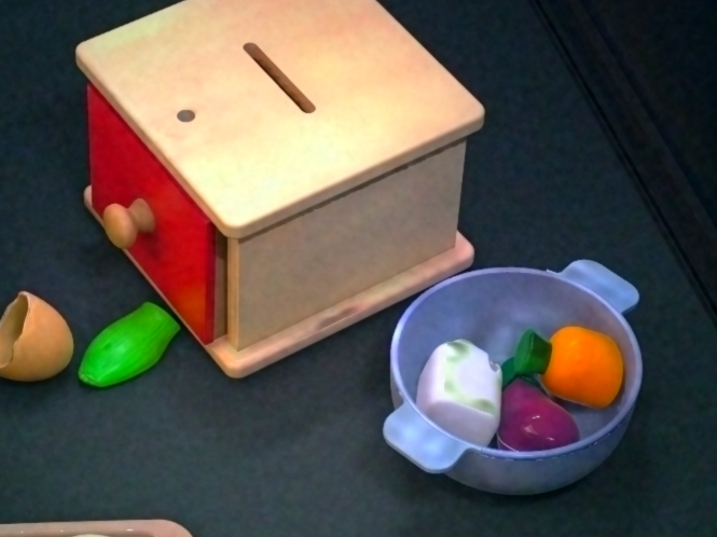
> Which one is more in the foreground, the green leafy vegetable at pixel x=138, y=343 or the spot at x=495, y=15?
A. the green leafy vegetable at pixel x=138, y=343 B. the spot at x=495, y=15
A.
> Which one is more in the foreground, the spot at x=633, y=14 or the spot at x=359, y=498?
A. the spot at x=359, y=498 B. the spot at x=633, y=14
A.
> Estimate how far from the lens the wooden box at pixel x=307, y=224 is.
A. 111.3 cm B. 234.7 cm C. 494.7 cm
A.
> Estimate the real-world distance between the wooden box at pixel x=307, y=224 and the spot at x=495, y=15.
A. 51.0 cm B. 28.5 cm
B.
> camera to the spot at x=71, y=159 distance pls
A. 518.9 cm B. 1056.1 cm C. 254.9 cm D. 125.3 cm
D.
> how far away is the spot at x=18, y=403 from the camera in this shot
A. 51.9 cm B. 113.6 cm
B.
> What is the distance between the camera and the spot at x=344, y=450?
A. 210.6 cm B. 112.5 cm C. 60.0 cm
B.
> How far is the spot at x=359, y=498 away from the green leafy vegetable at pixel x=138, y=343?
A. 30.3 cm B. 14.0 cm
B.
